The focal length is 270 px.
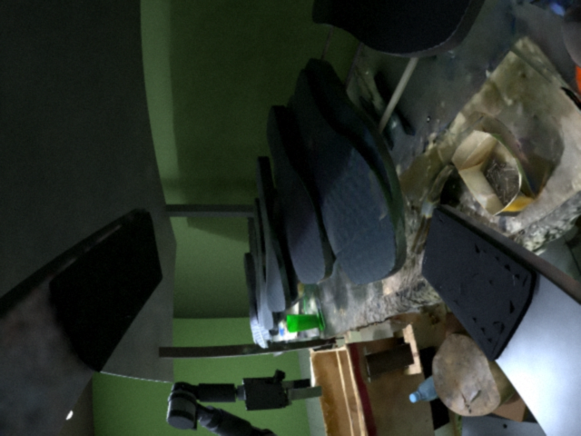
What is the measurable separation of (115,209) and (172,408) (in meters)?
0.45

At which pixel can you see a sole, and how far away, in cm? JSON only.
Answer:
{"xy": [276, 284], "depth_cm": 34.3}

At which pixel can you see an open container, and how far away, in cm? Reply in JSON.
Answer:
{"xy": [475, 145], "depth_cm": 25.7}

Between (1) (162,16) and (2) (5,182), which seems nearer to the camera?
(2) (5,182)

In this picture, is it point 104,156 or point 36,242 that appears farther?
point 104,156

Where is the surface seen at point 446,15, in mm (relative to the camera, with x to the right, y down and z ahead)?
(79, -103, 93)

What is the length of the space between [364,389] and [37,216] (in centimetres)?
90.7

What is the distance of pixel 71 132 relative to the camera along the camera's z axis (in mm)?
304

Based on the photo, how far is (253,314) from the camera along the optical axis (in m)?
0.60

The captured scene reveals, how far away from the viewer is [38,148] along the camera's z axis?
0.742ft

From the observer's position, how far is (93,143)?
38.5cm

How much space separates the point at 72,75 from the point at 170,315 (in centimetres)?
105.4

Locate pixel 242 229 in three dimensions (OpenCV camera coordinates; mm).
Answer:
(-284, 68, 1587)

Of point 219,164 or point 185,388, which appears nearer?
point 185,388

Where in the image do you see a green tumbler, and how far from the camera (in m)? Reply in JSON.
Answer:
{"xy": [302, 320], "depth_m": 0.923}

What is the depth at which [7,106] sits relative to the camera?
0.499 feet

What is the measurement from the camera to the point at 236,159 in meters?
1.13

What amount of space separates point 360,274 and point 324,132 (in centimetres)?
13.0

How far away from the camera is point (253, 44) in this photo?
28.71 inches

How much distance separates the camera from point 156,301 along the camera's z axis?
859 millimetres
